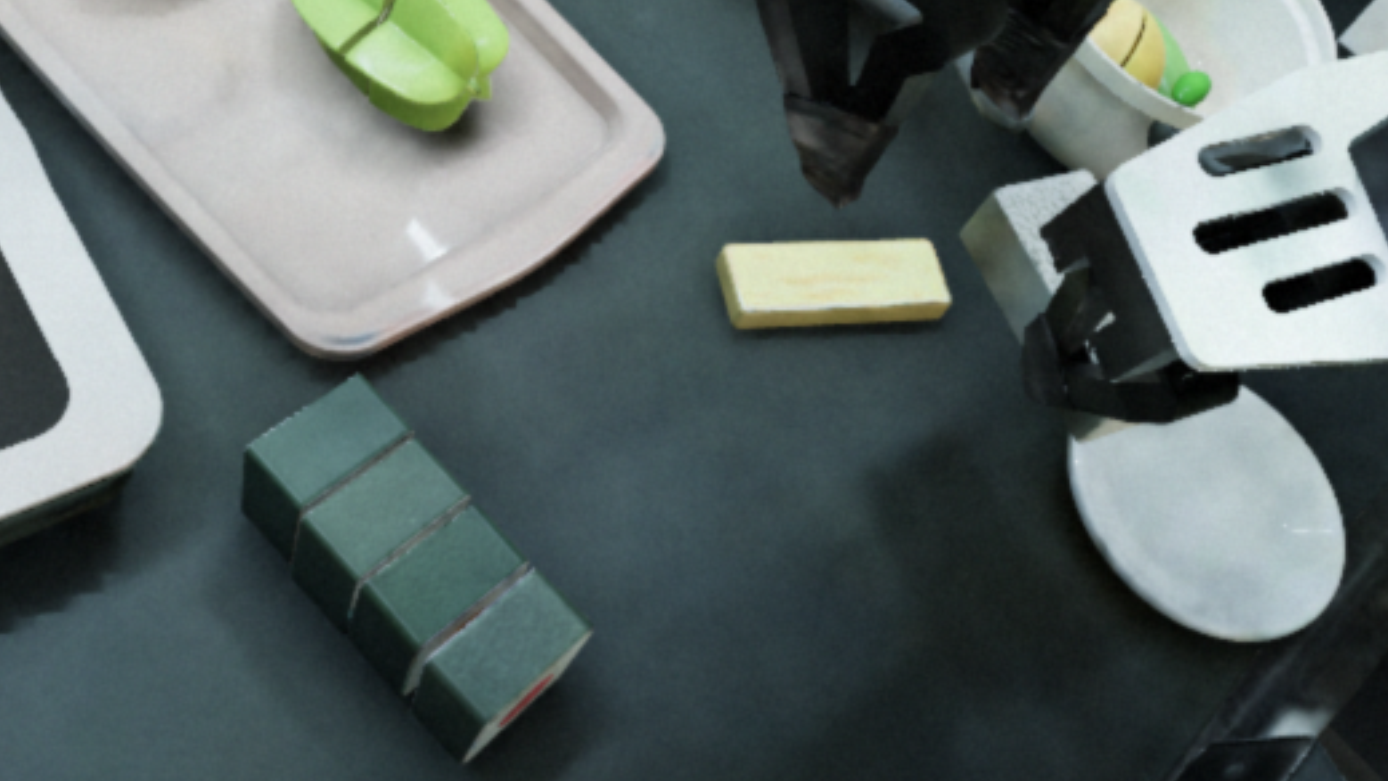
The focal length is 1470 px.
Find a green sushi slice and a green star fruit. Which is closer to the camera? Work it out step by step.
Green sushi slice: at (498, 656), depth ≈ 34.9 cm
Green star fruit: at (429, 94), depth ≈ 43.7 cm
Comparison: 34.9 < 43.7
Answer: green sushi slice
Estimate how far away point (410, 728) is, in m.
0.373
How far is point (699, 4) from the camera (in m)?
0.533
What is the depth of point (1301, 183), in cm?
29.7
